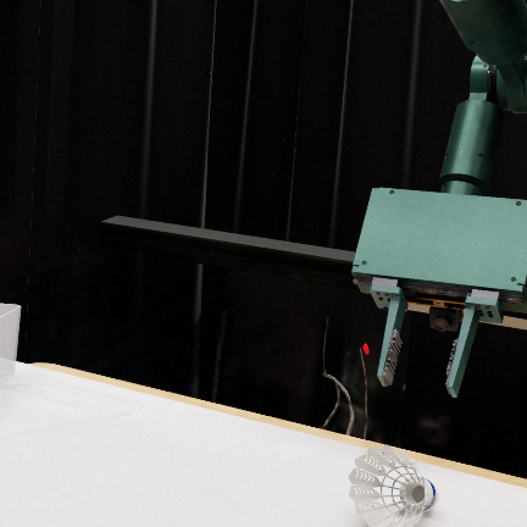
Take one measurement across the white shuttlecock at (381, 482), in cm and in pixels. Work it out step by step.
Real size ≈ 6.1 cm
Edge pixels: (357, 457), (417, 520)
Apparent size = √((417 - 357)² + (520 - 457)²) = 87 px
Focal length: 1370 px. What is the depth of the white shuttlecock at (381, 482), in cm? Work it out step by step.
Depth = focal length × real size / apparent size = 1370 × 6.1 / 87 = 96.1 cm
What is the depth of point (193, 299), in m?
2.622
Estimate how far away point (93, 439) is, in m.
1.194
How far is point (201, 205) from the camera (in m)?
2.599
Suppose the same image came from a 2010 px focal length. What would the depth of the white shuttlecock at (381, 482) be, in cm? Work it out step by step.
Depth = focal length × real size / apparent size = 2010 × 6.1 / 87 = 140.9 cm
